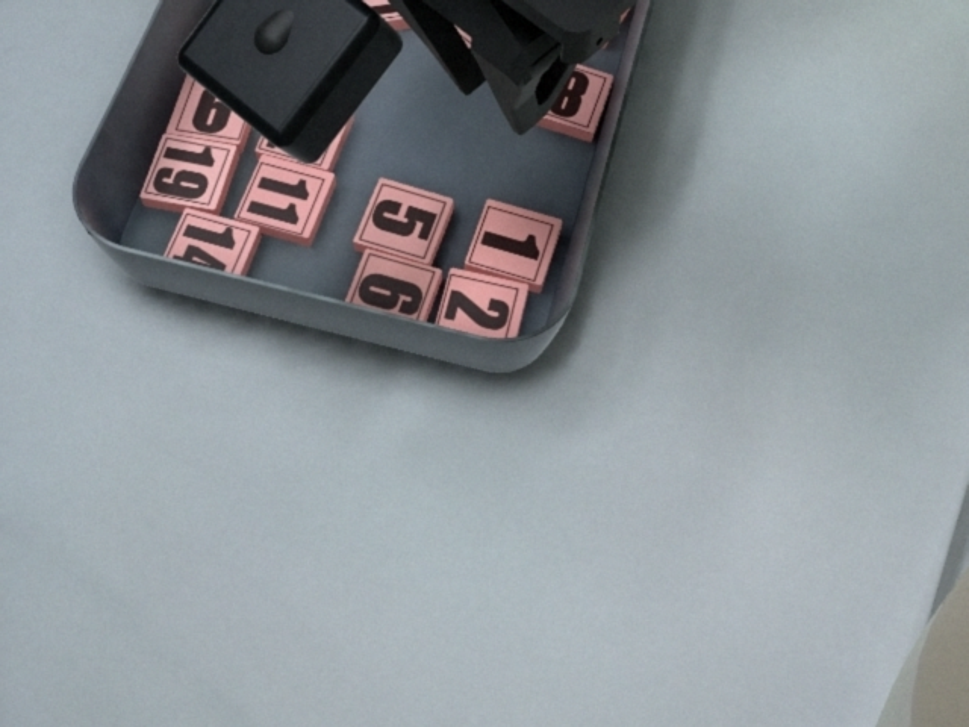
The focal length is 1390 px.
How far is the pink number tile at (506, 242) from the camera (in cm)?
51.5
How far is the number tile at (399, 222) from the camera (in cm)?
52.5
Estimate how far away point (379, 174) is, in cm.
53.9
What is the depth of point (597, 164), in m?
0.534
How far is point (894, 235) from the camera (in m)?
0.542
